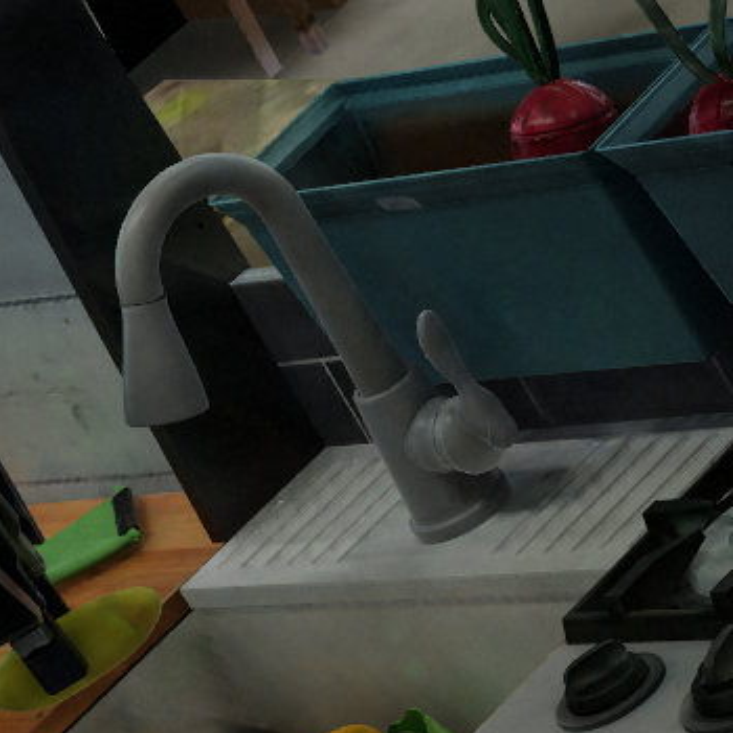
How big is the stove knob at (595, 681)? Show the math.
True span: about 3.5 cm
Opposite edges: (565, 702), (636, 655)
Span in the image = sqrt((636 - 565)^2 + (702 - 655)^2) = 85 px
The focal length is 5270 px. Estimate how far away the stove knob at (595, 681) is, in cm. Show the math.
Depth = focal length * true span / span in the image = 5270 * 3.5 / 85 = 217.0 cm
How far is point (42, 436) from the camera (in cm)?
269.0
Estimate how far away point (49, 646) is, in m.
2.343
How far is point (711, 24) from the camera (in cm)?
219.1
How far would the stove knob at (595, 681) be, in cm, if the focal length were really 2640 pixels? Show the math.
Depth = focal length * true span / span in the image = 2640 * 3.5 / 85 = 108.7 cm
